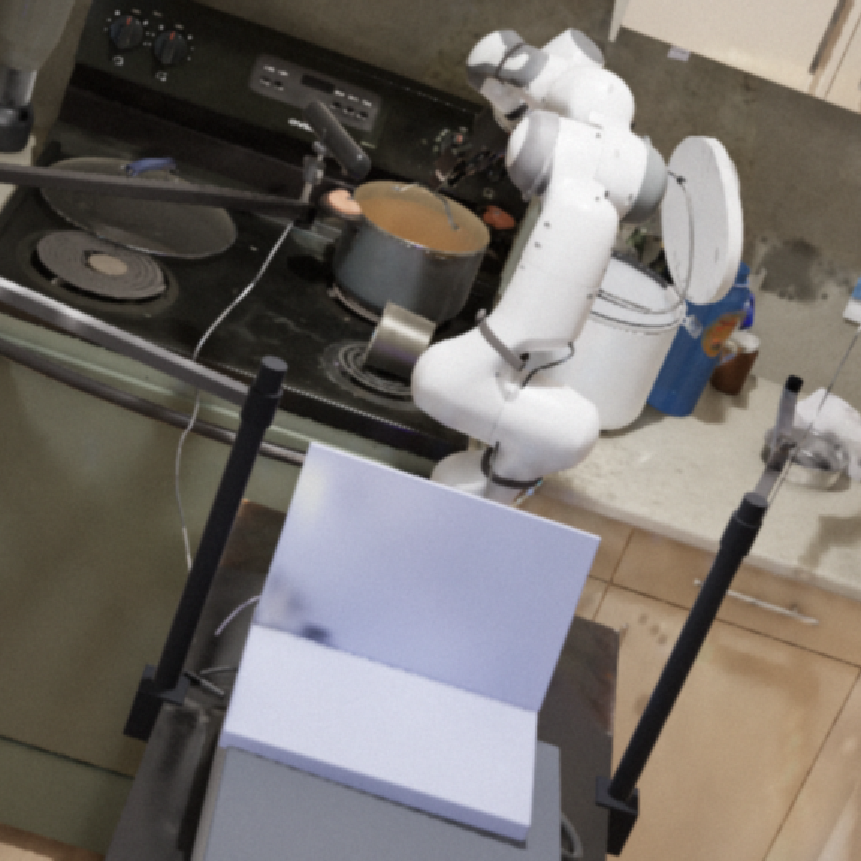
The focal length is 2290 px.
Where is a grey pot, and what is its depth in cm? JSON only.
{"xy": [422, 274], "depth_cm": 354.8}
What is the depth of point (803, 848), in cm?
379.1
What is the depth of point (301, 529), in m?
2.743
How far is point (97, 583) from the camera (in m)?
3.461
